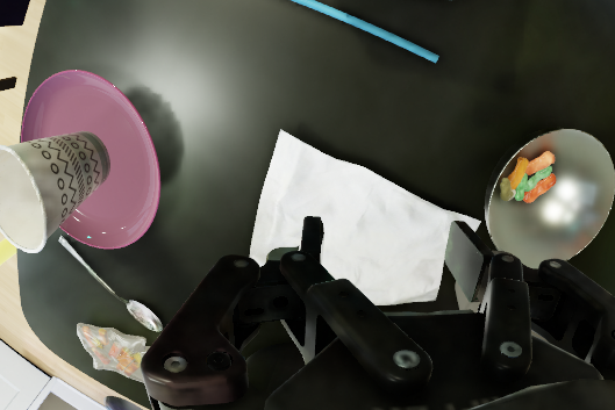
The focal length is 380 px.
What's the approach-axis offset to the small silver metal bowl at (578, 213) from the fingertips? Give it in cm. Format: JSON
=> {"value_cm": 10.4}
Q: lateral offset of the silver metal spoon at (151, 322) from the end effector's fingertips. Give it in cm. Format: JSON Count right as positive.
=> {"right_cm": -23.5}
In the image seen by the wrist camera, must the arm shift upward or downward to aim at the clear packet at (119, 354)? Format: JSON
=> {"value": "down"}
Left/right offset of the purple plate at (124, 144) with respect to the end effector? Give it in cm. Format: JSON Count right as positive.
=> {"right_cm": -21.7}
